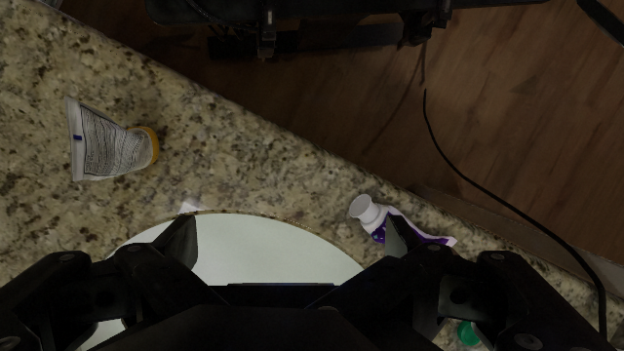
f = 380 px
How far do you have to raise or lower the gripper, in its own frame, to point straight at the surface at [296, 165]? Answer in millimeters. The up/down move of the end effector in its own frame that lines it up with the surface at [296, 165] is 21 millimeters down.
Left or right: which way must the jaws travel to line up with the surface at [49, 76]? The lateral correction needed for the surface at [49, 76] is to the left.
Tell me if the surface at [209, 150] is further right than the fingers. No.
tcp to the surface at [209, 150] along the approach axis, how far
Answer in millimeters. Depth-wise, along the approach, the surface at [209, 150] lies in front of the fingers by 249 millimeters.
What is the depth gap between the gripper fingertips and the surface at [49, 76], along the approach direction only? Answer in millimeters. To be level with the surface at [49, 76], the gripper must still advance 240 millimeters.
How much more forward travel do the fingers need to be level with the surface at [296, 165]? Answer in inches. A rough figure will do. The gripper's remaining advance to be level with the surface at [296, 165] is 10 inches.
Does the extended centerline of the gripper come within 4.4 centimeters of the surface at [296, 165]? Yes.
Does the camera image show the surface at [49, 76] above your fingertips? Yes.
